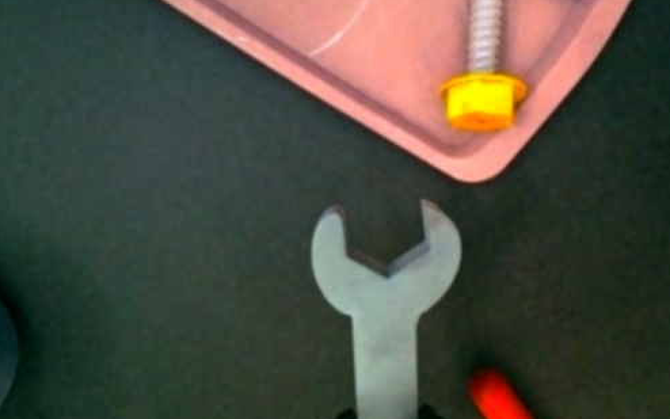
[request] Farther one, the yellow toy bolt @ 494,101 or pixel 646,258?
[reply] pixel 646,258
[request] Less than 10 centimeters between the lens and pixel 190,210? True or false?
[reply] false
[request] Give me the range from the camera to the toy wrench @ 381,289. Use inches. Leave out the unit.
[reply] 4.0
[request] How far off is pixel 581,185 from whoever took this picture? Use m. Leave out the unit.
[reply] 0.144
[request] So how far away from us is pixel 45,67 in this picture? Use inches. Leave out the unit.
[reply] 7.3
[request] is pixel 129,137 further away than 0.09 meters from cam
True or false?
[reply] true
